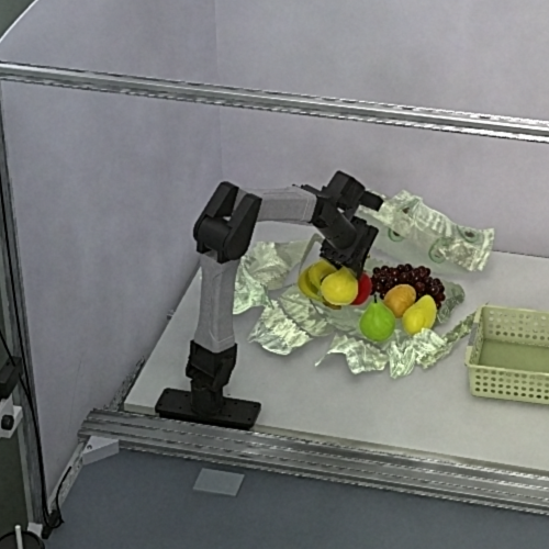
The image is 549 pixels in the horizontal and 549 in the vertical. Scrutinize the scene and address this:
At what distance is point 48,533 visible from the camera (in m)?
3.677

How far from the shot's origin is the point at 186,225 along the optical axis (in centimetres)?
429.7

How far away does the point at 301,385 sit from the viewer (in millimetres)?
4008

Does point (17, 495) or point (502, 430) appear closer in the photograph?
point (502, 430)

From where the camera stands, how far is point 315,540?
144.19 inches

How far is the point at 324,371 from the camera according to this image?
4.045 meters

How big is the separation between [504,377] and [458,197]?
0.589 meters

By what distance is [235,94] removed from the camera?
3.052 metres

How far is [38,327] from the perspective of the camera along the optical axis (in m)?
3.624

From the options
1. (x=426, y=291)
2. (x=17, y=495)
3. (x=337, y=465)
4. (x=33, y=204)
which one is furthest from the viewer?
(x=17, y=495)

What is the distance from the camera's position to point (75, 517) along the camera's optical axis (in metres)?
3.728

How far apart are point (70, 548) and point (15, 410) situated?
0.318 metres

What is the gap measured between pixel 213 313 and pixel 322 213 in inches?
11.68

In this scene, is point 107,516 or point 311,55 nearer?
point 107,516

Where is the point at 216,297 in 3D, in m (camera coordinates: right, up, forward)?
(-0.107, -0.042, 3.780)

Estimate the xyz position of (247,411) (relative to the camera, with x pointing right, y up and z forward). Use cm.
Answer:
(-5.2, -26.4, 391.1)

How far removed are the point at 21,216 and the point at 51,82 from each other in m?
0.399
